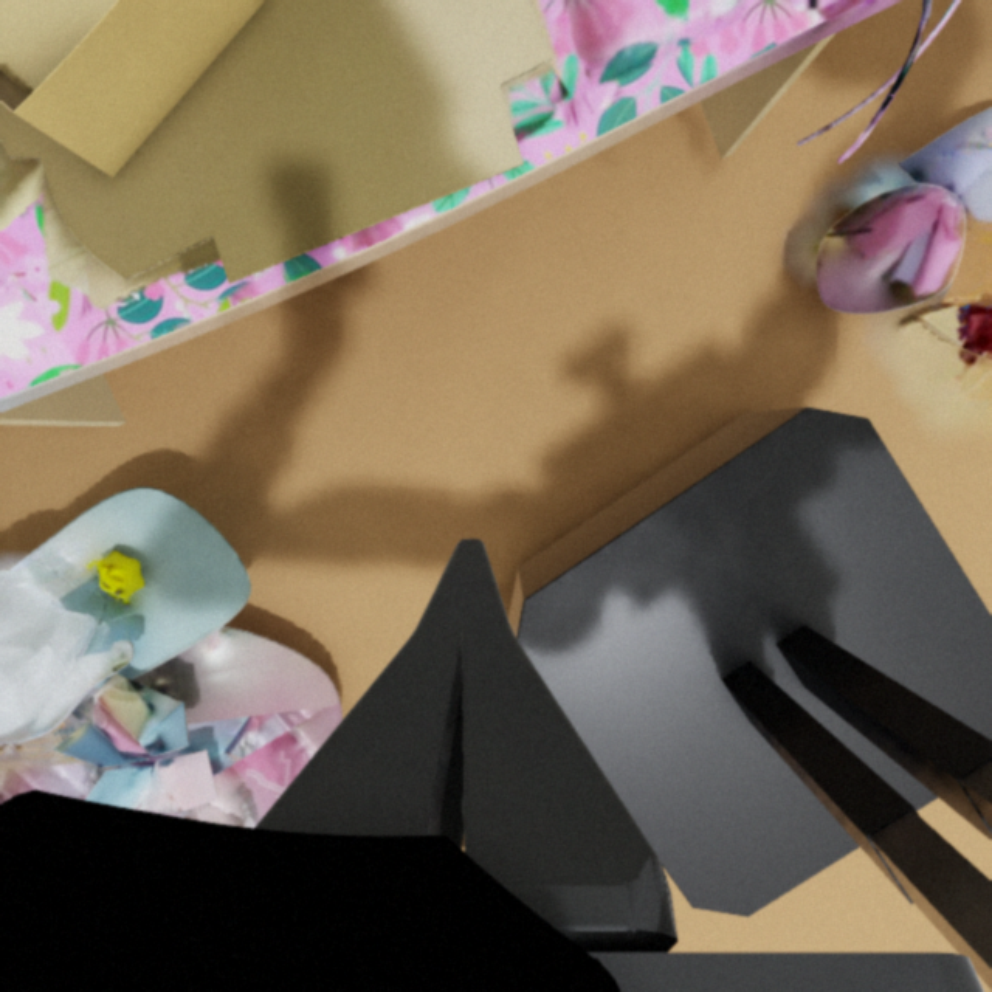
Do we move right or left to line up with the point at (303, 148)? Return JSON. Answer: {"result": "left"}
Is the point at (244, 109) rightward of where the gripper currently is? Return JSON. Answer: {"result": false}
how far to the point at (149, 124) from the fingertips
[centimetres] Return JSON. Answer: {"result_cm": 34.8}
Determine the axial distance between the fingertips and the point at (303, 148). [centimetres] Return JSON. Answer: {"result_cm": 29.5}
